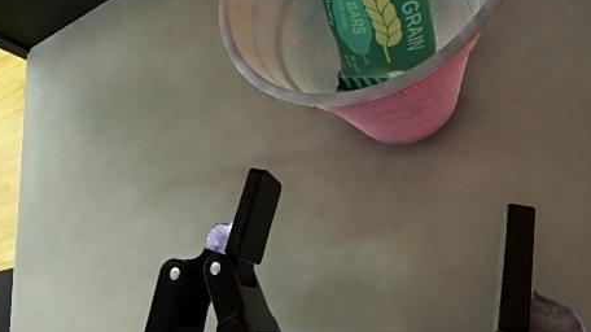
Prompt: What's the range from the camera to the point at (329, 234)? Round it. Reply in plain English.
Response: Along the camera's viewing axis, the point at (329, 234) is 0.23 m out.

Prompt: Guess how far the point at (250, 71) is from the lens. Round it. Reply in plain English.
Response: Seen from the camera, the point at (250, 71) lies at a depth of 0.12 m.

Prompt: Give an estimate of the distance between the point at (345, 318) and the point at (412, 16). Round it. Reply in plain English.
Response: The distance of the point at (345, 318) from the point at (412, 16) is about 0.15 m.

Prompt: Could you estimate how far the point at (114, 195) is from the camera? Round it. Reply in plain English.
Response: The distance between the lens and the point at (114, 195) is 0.30 m.

